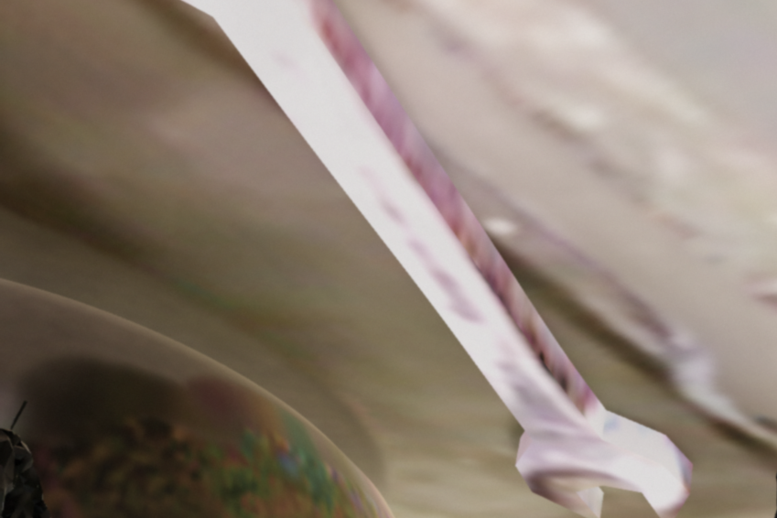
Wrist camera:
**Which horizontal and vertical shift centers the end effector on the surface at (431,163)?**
right by 0.1 cm, up by 0.6 cm

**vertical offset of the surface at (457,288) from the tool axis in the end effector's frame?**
down by 1.7 cm

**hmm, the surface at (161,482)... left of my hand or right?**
left

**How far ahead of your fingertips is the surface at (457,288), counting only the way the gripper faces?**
~6.0 cm

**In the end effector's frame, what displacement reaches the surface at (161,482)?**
left by 3.7 cm, down by 3.7 cm, forward by 4.1 cm

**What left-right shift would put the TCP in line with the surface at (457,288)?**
right by 0.4 cm

